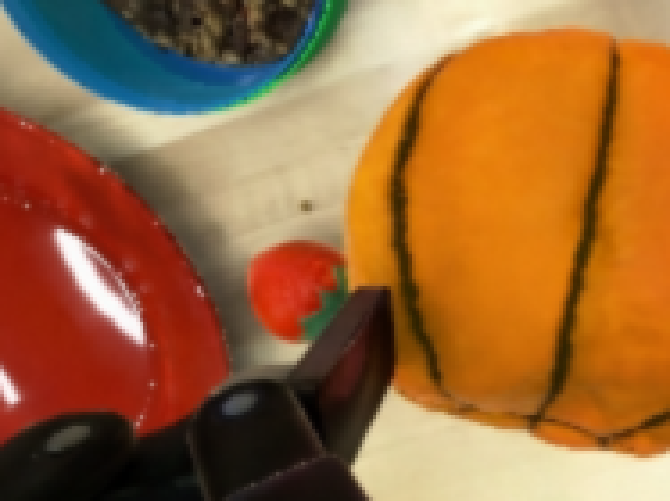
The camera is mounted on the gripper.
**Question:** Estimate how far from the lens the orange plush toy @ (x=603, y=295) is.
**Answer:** Approx. 9.4 centimetres.

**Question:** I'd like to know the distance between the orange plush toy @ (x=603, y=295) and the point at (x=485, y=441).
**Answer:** Approx. 21.7 centimetres.

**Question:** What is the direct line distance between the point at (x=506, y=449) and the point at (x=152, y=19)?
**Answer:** Approx. 26.1 centimetres.

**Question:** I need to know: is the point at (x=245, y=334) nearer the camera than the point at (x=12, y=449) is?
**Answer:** No.

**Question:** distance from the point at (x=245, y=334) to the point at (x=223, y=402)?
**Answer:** Approx. 23.4 centimetres.

